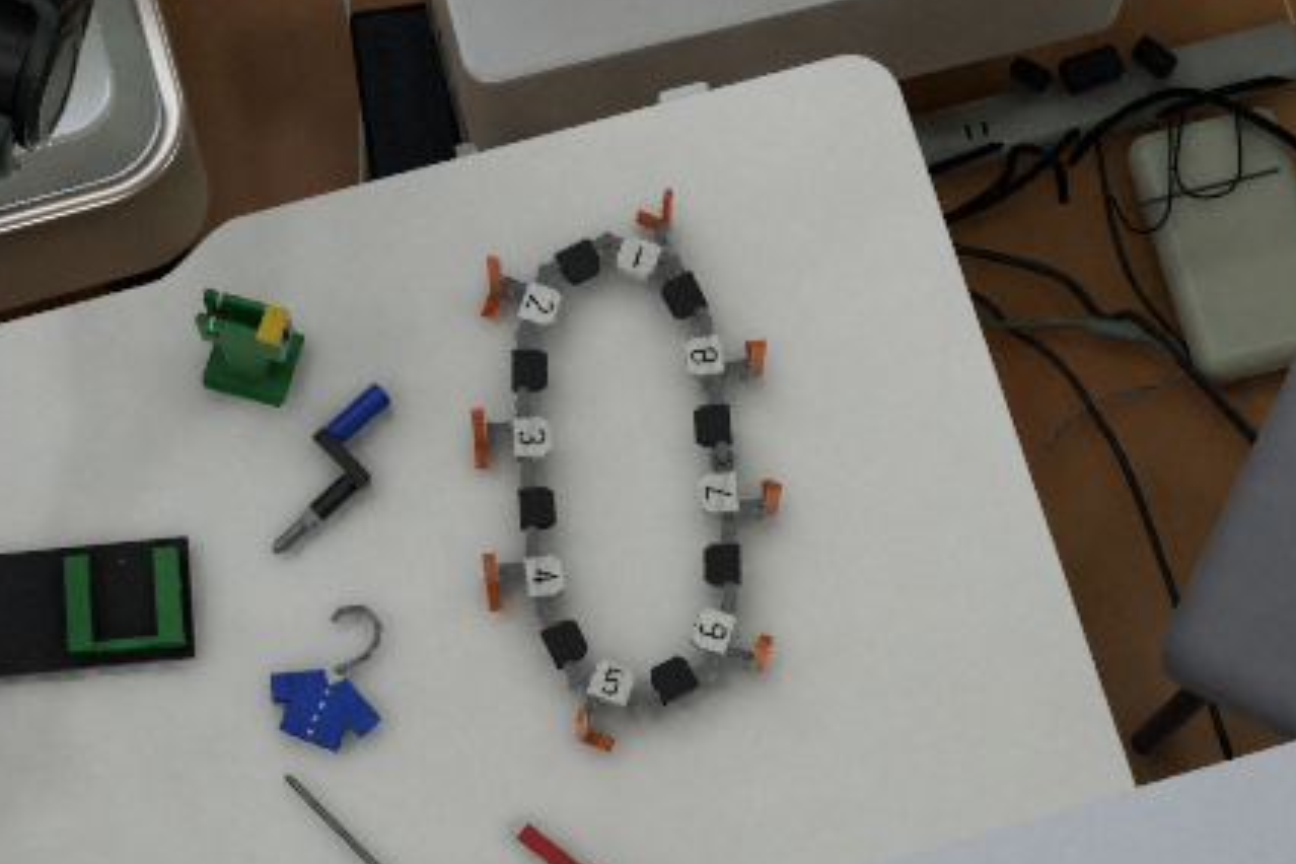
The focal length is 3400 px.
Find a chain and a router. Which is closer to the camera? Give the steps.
Chain: at (573, 649), depth: about 185.2 cm
Router: at (1227, 302), depth: about 267.8 cm
Compare the depths: 185.2 < 267.8
Closer: chain
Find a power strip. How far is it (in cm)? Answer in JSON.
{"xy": [1057, 104], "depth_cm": 274.0}
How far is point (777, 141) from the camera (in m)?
1.971
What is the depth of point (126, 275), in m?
2.471
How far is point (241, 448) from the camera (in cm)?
191.2
